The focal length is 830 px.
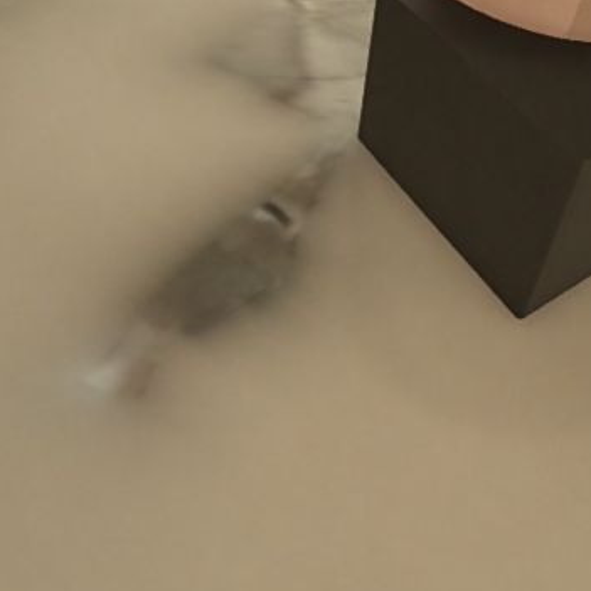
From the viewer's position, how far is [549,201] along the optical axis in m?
0.527

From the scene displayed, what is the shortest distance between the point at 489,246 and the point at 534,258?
0.166 feet

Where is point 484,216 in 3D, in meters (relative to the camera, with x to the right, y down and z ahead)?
(0.137, -0.059, 0.597)

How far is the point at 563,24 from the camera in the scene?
54.4 centimetres

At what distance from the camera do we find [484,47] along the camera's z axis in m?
0.584

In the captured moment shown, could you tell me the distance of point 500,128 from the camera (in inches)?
21.76

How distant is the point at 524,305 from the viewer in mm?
584

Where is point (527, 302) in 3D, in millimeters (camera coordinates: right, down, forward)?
(166, 3, 581)

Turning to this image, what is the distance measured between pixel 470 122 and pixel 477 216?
0.223 feet

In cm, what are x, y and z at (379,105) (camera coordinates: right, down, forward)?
(7.0, -15.7, 68.9)

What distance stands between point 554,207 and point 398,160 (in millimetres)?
189

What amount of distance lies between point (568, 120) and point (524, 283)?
0.115 m

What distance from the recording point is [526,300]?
58.0cm

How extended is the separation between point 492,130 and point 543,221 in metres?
0.073

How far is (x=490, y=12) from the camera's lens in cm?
55.5

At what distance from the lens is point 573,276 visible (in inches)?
24.00

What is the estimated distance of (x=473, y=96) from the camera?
570mm
